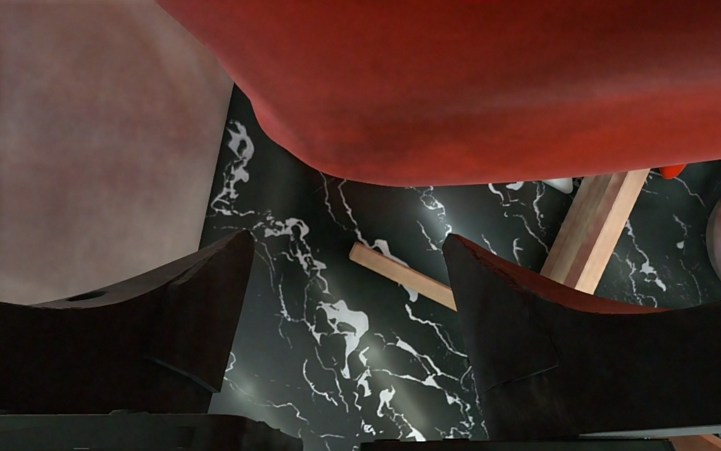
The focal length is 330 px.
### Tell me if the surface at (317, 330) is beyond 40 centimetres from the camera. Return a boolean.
false

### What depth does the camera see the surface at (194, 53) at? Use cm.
18.0 centimetres

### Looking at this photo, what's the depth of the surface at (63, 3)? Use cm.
10.3 centimetres

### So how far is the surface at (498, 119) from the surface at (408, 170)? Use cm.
6.7 centimetres

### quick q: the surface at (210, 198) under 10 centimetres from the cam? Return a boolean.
false

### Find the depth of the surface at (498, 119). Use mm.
68 millimetres

